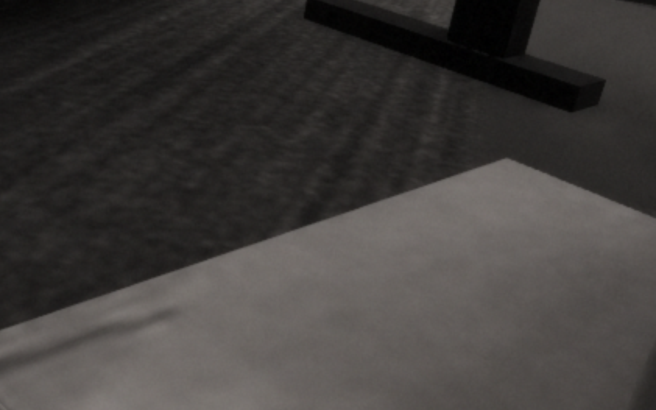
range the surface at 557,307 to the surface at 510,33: 0.626m
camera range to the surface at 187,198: 0.553m
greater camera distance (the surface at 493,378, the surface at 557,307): the surface at 557,307
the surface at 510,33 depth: 0.957m
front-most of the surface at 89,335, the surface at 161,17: the surface at 89,335
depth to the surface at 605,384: 0.336m
